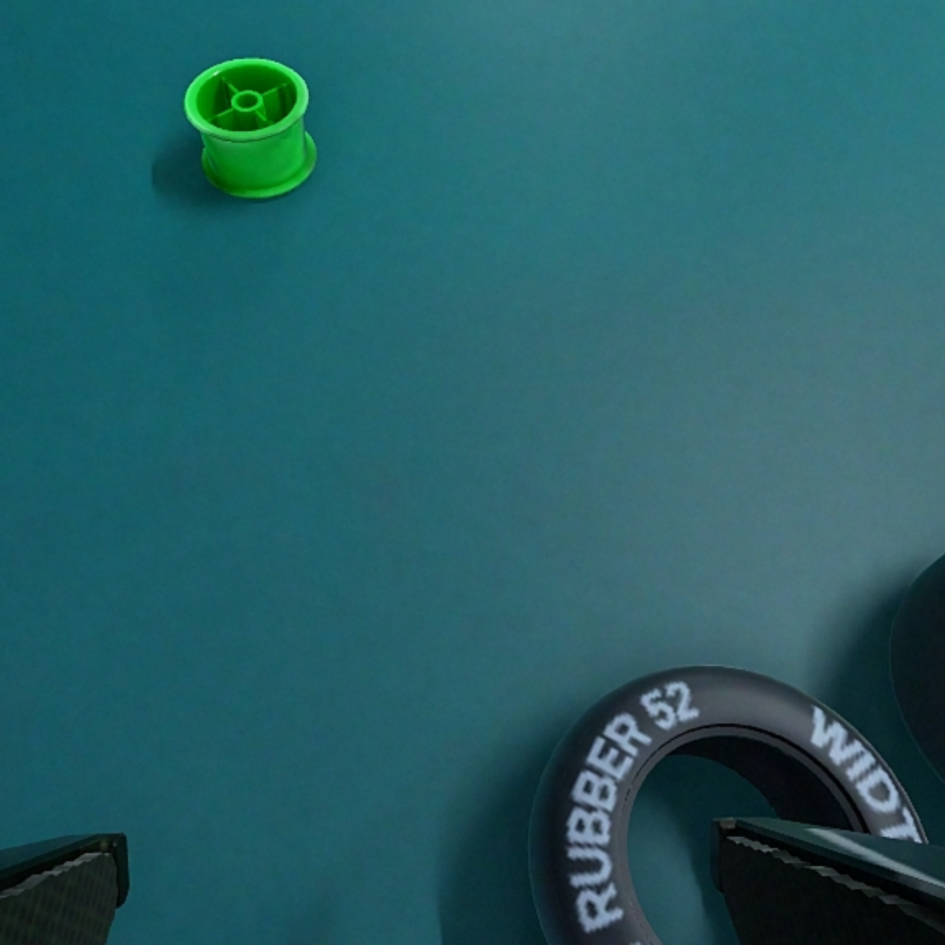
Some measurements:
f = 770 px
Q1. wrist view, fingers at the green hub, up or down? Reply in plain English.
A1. In my own camera frame, to point at the green hub I have to go up.

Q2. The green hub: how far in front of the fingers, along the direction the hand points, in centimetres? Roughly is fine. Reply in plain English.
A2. In the pointing direction, the distance still to close between the jaws and the green hub is 10 cm.

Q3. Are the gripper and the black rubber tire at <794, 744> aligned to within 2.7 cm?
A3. No

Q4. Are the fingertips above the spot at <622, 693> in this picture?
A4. No.

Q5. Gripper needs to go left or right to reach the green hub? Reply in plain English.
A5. Aligning the TCP with the green hub requires a shift to the left.

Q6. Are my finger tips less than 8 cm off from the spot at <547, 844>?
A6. Yes

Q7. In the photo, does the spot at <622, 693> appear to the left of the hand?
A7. No

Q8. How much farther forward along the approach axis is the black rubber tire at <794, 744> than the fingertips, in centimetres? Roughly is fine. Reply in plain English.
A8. The forward distance from the fingertips along the gripper's pointing direction to the black rubber tire at <794, 744> is 3 cm.

